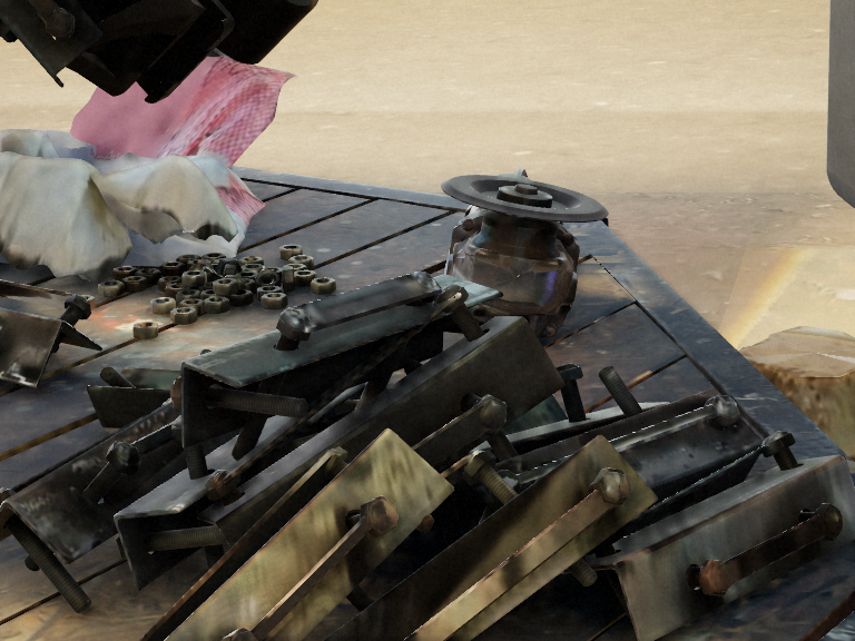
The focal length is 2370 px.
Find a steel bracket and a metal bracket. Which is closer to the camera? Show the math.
Steel bracket: at (520, 368), depth ≈ 93.8 cm
Metal bracket: at (32, 349), depth ≈ 117.7 cm
Compare the depths: 93.8 < 117.7
Closer: steel bracket
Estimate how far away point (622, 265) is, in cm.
136.6
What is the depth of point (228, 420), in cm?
90.6
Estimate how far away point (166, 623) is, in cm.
82.9
